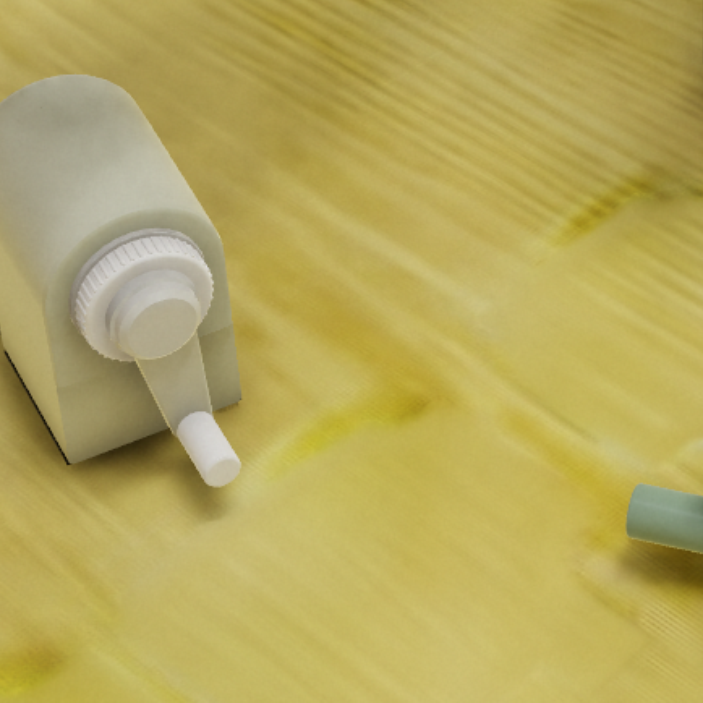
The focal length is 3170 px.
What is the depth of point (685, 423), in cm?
81.2
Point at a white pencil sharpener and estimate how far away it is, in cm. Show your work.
Location: (97, 196)
Endpoints: (51, 77), (151, 433)
Apparent size = sqrt((151 - 51)^2 + (433 - 77)^2) = 370 px
Real size: about 9.5 cm
Depth = focal length * real size / apparent size = 3170 * 9.5 / 370 = 81.4 cm
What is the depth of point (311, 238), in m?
0.87
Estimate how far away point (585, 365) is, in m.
0.83
